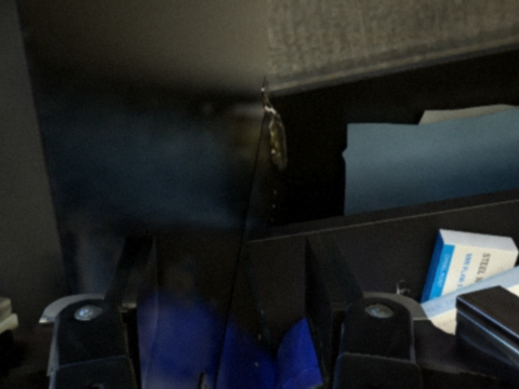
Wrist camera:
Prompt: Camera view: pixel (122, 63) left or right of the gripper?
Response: left

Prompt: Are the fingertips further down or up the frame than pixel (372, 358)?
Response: up

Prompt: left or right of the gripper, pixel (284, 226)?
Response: right

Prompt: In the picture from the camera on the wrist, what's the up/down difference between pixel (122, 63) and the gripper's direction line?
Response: up 46 mm

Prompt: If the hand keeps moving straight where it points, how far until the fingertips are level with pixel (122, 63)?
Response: around 34 mm

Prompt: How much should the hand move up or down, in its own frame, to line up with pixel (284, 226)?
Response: down 126 mm

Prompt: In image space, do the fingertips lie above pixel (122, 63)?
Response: no

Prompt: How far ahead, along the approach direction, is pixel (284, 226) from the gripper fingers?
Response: around 349 mm

